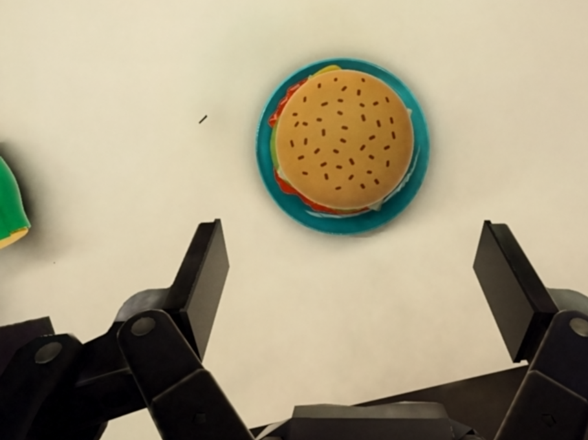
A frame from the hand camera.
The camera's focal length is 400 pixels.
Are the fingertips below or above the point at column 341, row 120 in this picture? below
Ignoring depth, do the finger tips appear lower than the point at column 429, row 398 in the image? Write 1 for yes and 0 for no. 0
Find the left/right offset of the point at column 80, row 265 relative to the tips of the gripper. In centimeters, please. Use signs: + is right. -16.2
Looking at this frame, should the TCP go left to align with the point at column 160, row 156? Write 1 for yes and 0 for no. 1
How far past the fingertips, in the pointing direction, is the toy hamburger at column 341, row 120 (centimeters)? 3.9
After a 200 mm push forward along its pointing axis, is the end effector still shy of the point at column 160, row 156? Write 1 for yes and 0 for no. 0
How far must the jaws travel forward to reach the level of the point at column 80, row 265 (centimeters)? 6.7
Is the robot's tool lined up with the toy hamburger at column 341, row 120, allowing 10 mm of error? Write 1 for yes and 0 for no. 0
